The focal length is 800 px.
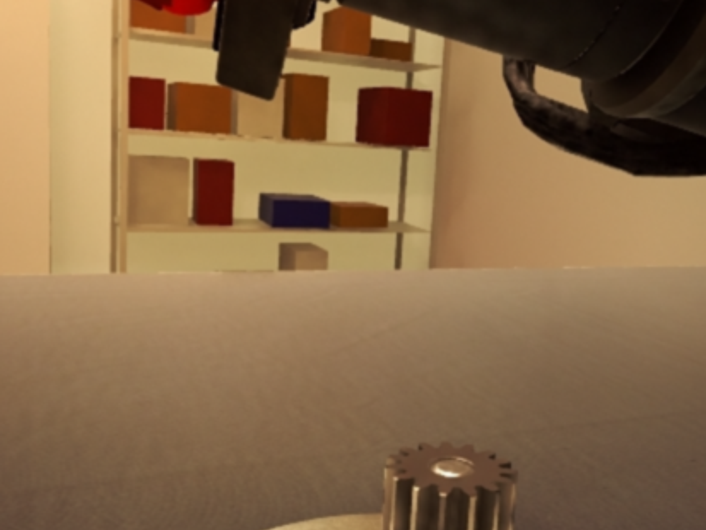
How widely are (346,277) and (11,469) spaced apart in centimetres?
47.8

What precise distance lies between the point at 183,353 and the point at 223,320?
0.291ft

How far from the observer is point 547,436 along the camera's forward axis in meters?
0.375

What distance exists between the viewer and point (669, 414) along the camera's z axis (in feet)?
1.356

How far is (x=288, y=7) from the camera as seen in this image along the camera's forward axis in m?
0.150

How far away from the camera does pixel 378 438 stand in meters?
0.365

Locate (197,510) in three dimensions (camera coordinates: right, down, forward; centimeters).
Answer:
(-5.5, 8.8, 29.1)

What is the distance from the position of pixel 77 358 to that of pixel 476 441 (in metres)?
0.241

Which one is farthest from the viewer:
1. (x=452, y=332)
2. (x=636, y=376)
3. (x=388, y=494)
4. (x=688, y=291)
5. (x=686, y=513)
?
(x=688, y=291)

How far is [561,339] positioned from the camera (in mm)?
570

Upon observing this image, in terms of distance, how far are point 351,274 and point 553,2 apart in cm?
66.8

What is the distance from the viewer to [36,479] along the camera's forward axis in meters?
0.313

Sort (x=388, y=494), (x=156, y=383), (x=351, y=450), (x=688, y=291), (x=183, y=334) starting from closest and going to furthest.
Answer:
(x=388, y=494), (x=351, y=450), (x=156, y=383), (x=183, y=334), (x=688, y=291)

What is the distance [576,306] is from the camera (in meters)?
0.692

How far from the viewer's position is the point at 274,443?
35.5 centimetres

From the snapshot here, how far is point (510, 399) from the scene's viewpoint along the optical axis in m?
0.429

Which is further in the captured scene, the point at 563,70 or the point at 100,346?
the point at 100,346

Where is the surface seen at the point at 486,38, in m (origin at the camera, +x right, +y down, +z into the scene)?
(0.025, -0.042, 0.146)

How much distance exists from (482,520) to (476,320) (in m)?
0.385

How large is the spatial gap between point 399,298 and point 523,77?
494 millimetres

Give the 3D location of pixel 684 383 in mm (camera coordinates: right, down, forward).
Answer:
(203, 73, 471)

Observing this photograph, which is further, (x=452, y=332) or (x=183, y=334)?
(x=452, y=332)
